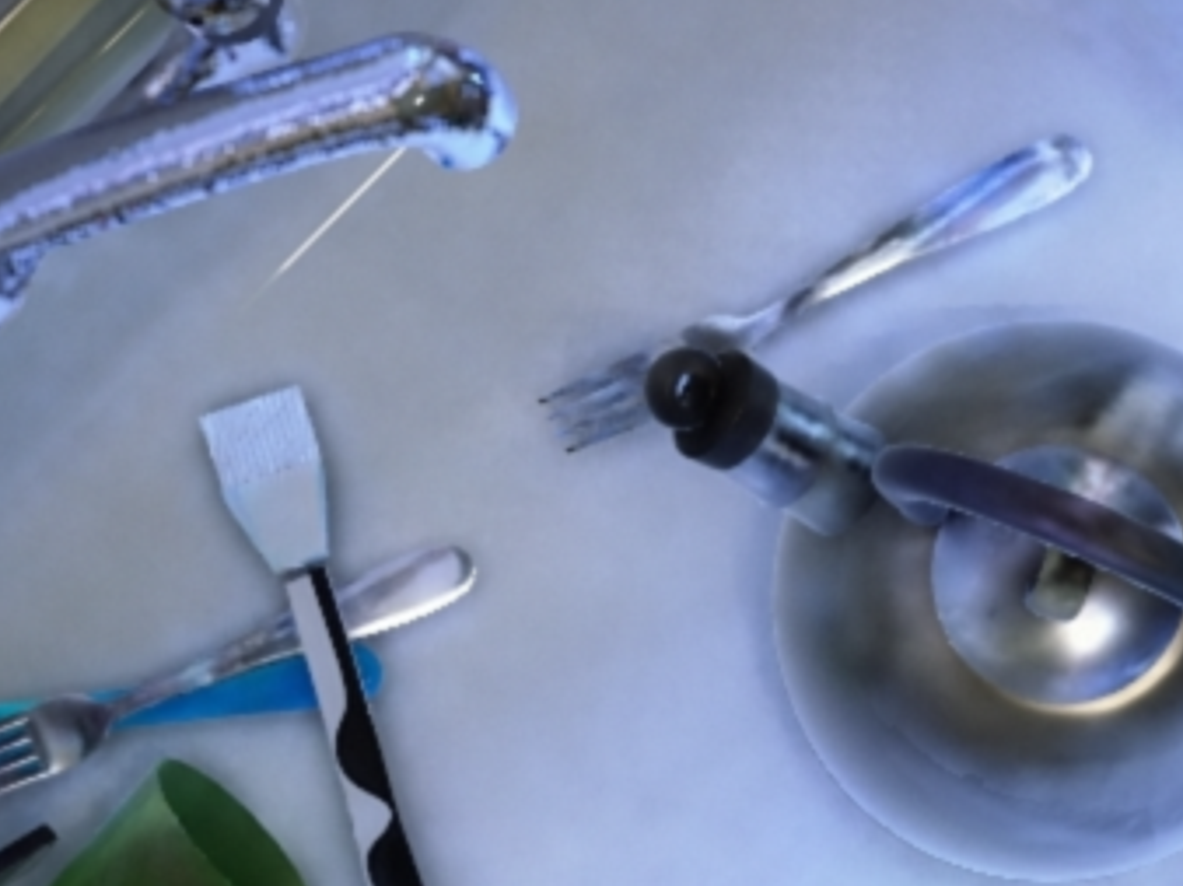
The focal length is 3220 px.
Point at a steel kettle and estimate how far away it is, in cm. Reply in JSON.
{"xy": [883, 471], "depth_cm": 95.3}
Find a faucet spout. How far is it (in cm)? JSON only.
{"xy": [85, 173], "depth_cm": 78.9}
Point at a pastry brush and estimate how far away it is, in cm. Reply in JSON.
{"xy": [351, 733], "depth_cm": 111.5}
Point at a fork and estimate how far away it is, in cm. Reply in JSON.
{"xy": [64, 723], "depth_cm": 112.5}
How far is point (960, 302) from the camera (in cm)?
115.0
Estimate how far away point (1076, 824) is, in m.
1.023
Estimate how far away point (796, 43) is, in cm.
115.8
